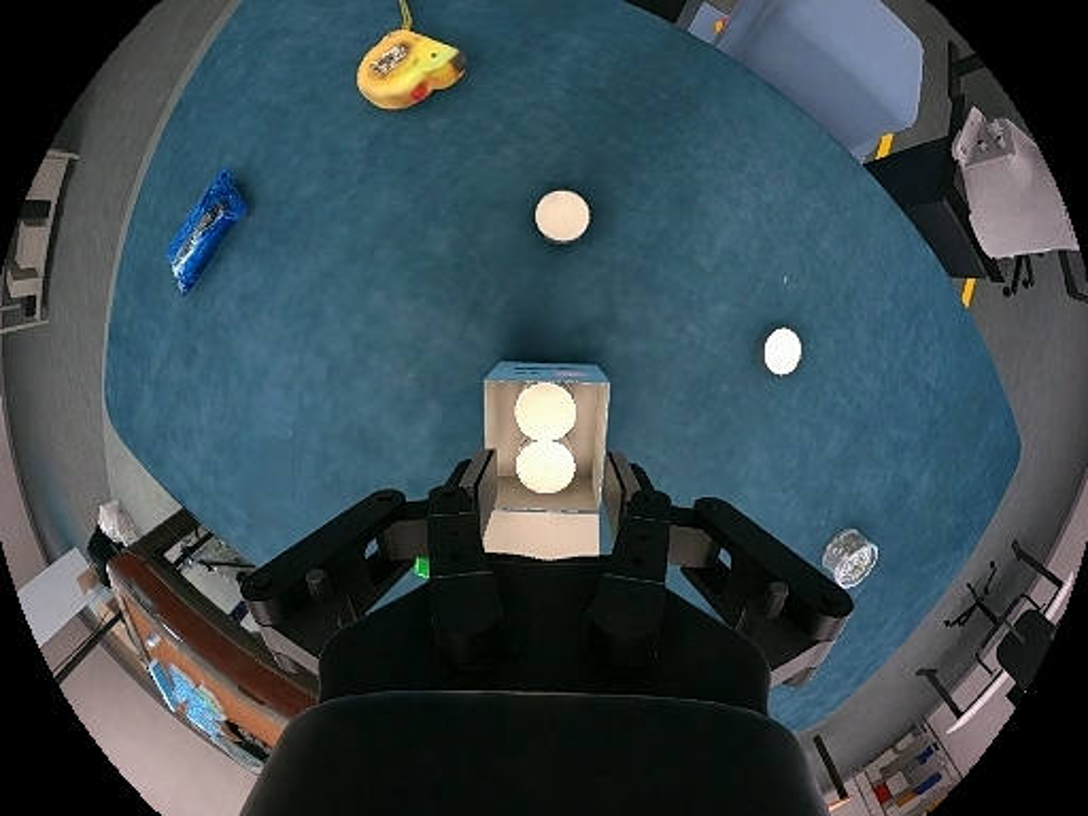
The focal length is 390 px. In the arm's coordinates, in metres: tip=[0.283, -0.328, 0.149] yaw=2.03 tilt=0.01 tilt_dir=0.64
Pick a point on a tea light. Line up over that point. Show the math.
Tea light: pixel (772, 358)
Spot straight below the gripper: (551, 412)
Error right in the picture ≈ 0.175 m
Error up in the picture ≈ 0.037 m
Picture right, in the arm's axes = (cos(yaw), sin(yaw)) = (cos(2.03), sin(2.03)) = (-0.443, 0.896)
Picture up, in the arm's axes = (-sin(yaw), cos(yaw)) = (-0.896, -0.443)
Move = error right × picture right + error up × picture up = 0.175 × (-0.443, 0.896) + 0.037 × (-0.896, -0.443) = (-0.111, 0.140) m
Target = tip + move = (0.283, -0.328) + (-0.111, 0.140) = (0.172, -0.188) m
Distance to move = √((-0.111)² + 0.140²) = 0.179 m
Lined up before the move (within 0.02 m)? 0.179 ≥ 0.02, so no
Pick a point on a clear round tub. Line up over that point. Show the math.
Clear round tub: pixel (844, 545)
Spot straight below the gripper: (551, 412)
Error right in the picture ≈ 0.322 m
Error up in the picture ≈ -0.152 m
Picture right, in the arm's axes = (cos(yaw), sin(yaw)) = (cos(2.03), sin(2.03)) = (-0.443, 0.896)
Picture up, in the arm's axes = (-sin(yaw), cos(yaw)) = (-0.896, -0.443)
Move = error right × picture right + error up × picture up = 0.322 × (-0.443, 0.896) + (-0.152) × (-0.896, -0.443) = (-0.006, 0.356) m
Target = tip + move = (0.283, -0.328) + (-0.006, 0.356) = (0.277, 0.028) m
Distance to move = √((-0.006)² + 0.356²) = 0.356 m
Lined up before the move (within 0.02 m)? 0.356 ≥ 0.02, so no
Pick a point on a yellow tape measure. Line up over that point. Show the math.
Yellow tape measure: pixel (404, 86)
Spot straight below the gripper: (551, 412)
Error right in the picture ≈ -0.112 m
Error up in the picture ≈ 0.241 m
Picture right, in the arm's axes = (cos(yaw), sin(yaw)) = (cos(2.03), sin(2.03)) = (-0.443, 0.896)
Picture up, in the arm's axes = (-sin(yaw), cos(yaw)) = (-0.896, -0.443)
Move = error right × picture right + error up × picture up = -0.112 × (-0.443, 0.896) + 0.241 × (-0.896, -0.443) = (-0.166, -0.207) m
Target = tip + move = (0.283, -0.328) + (-0.166, -0.207) = (0.117, -0.535) m
Distance to move = √((-0.166)² + (-0.207)²) = 0.265 m
Lined up before the move (within 0.02 m)? 0.265 ≥ 0.02, so no
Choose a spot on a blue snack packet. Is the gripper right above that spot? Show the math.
Blue snack packet: pixel (226, 200)
Spot straight below the gripper: (551, 412)
Error right in the picture ≈ -0.297 m
Error up in the picture ≈ 0.182 m
Picture right, in the arm's axes = (cos(yaw), sin(yaw)) = (cos(2.03), sin(2.03)) = (-0.443, 0.896)
Picture up, in the arm's axes = (-sin(yaw), cos(yaw)) = (-0.896, -0.443)
Move = error right × picture right + error up × picture up = -0.297 × (-0.443, 0.896) + 0.182 × (-0.896, -0.443) = (-0.032, -0.347) m
Target = tip + move = (0.283, -0.328) + (-0.032, -0.347) = (0.251, -0.675) m
Distance to move = √((-0.032)² + (-0.347)²) = 0.348 m
Lined up (within 0.02 m)? 0.348 ≥ 0.02, so no
